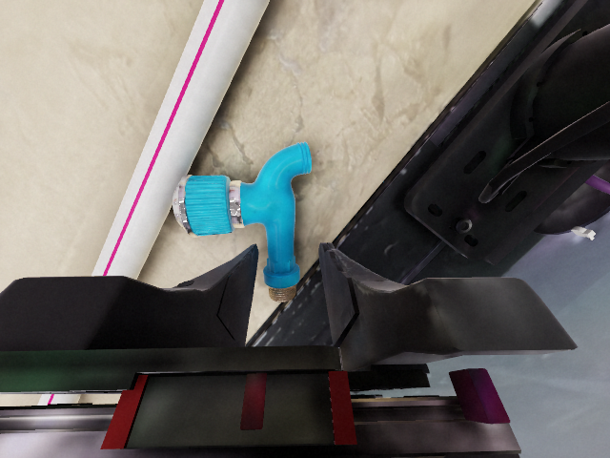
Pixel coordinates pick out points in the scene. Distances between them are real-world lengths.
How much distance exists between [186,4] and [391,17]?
0.397 ft

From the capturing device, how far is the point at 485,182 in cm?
13.2

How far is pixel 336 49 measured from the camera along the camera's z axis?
131 millimetres

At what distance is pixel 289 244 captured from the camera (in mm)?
144

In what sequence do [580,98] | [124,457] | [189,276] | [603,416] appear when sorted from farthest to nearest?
[603,416]
[189,276]
[580,98]
[124,457]

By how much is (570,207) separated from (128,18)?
0.36 m

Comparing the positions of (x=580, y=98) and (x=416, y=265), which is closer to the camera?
(x=580, y=98)

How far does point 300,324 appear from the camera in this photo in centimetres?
18.2

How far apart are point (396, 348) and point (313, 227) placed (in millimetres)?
116

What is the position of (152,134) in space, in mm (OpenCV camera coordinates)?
(-86, -53, 118)

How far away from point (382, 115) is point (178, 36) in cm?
13.5

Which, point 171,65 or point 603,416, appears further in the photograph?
point 603,416

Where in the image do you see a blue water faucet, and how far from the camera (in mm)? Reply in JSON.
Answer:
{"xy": [260, 201], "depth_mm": 128}

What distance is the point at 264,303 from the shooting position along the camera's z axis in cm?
18.1

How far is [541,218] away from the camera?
14.5 cm

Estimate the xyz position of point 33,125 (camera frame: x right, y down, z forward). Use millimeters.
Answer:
(-176, -67, 137)

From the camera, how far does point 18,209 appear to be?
0.497 ft

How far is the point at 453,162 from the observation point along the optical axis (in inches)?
5.03
